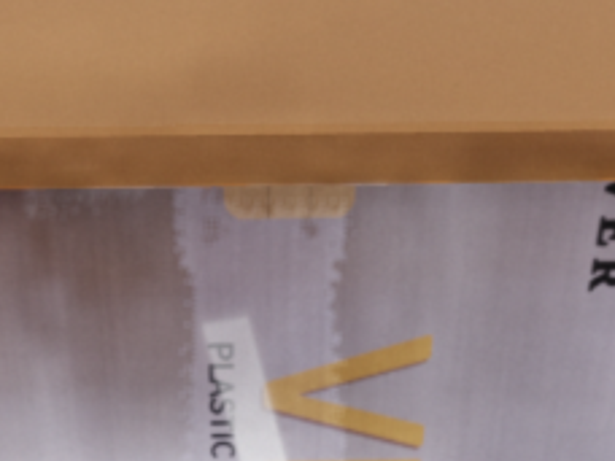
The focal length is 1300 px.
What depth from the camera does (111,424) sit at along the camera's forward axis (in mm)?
96

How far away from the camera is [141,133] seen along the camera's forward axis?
45 mm

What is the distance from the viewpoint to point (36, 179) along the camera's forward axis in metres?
0.045

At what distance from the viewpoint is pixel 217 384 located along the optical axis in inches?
3.73

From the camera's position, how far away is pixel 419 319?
0.303 feet

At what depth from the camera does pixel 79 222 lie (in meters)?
0.086

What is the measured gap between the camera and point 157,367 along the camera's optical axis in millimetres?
94

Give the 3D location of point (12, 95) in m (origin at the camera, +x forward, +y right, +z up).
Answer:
(0.047, -0.011, 0.005)

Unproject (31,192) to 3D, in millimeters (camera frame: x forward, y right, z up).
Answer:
(84, -18, 2)

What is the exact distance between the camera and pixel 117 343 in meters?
0.092

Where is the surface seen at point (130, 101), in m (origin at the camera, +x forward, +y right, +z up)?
(0.047, -0.006, 0.005)

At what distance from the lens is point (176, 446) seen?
0.098 metres
